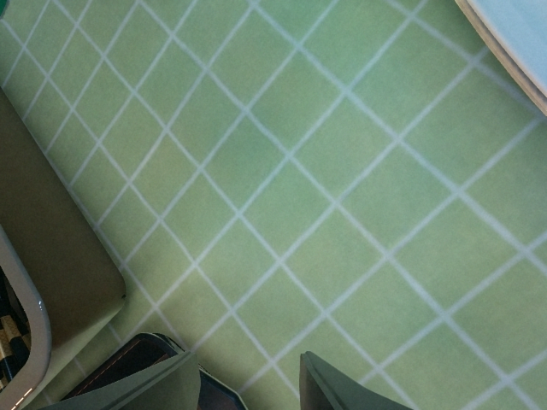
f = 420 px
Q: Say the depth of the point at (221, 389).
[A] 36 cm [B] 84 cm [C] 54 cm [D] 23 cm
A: [D] 23 cm
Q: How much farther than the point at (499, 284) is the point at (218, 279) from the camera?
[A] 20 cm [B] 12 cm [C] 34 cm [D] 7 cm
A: [D] 7 cm
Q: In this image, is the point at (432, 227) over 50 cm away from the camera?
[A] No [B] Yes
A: [A] No
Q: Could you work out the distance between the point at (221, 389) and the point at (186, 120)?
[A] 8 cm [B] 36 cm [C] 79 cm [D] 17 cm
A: [D] 17 cm
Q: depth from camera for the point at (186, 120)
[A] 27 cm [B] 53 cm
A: [A] 27 cm
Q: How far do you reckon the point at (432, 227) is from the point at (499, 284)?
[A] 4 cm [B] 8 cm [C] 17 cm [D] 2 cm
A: [A] 4 cm
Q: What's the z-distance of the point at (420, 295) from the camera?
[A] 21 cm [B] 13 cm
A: [A] 21 cm
